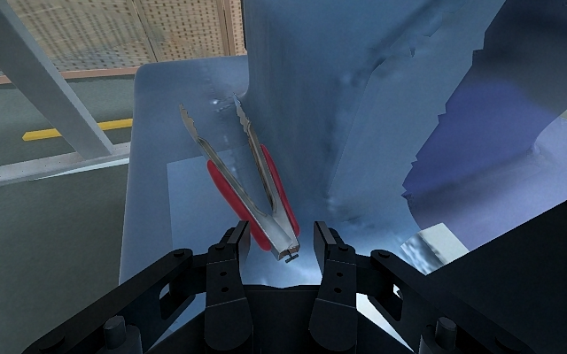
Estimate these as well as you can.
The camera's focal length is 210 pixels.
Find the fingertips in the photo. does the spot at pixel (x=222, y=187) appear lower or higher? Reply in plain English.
In the photo, the spot at pixel (x=222, y=187) appears higher than the fingertips.

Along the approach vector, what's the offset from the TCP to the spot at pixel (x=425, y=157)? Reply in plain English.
The approach depth from the fingertips to the spot at pixel (x=425, y=157) is about 0.044 meters.

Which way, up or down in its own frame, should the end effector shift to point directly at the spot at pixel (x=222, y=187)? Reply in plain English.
To aim directly at the spot at pixel (x=222, y=187), the end effector must shift, in its own frame, up.

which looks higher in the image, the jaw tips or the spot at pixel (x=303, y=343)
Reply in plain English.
The jaw tips are higher in the image.

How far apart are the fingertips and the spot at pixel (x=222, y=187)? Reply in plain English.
The Euclidean distance from the gripper fingertips to the spot at pixel (x=222, y=187) is 0.068 meters.

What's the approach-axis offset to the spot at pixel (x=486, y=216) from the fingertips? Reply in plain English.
In the pointing direction, the distance still to close between the jaws and the spot at pixel (x=486, y=216) is 0.071 meters.

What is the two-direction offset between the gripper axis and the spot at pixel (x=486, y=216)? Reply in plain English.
To center the spot at pixel (x=486, y=216) on the tool axis, the gripper moves 0.215 meters right and 0.012 meters down.

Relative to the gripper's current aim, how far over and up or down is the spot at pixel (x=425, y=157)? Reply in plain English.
For the TCP to aim directly at the spot at pixel (x=425, y=157), the required in-plane correction is 0.126 meters right and 0.052 meters up.

